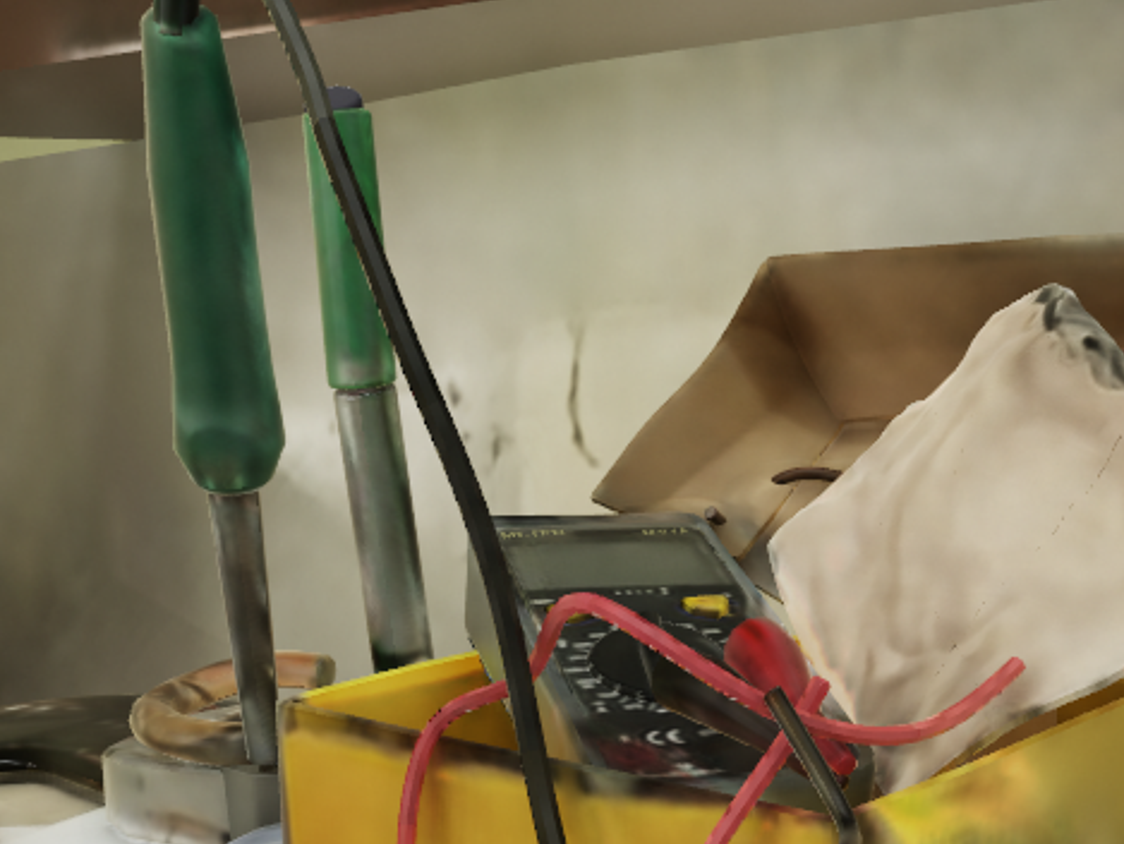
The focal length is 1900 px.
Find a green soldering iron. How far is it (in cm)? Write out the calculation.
Position in the image: (180, 87)
Edges: (167, 342), (268, 332)
Span in the image = √((268 − 167)² + (342 − 332)²) = 101 px
True span ≈ 2.5 cm
Distance from the camera = focal length × true span / span in the image = 1900 × 2.5 / 101 = 47.0 cm
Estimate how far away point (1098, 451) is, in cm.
42.3
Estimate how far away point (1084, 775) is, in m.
0.425
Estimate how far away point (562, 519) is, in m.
0.525
